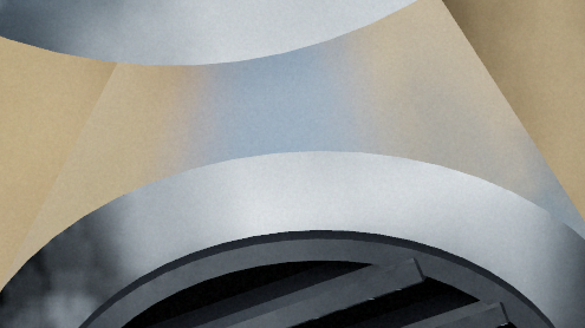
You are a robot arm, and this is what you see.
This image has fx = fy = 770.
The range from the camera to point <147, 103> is 98 millimetres.
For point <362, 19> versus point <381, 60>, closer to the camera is point <362, 19>.
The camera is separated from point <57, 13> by 68 millimetres.
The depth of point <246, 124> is 81 millimetres.
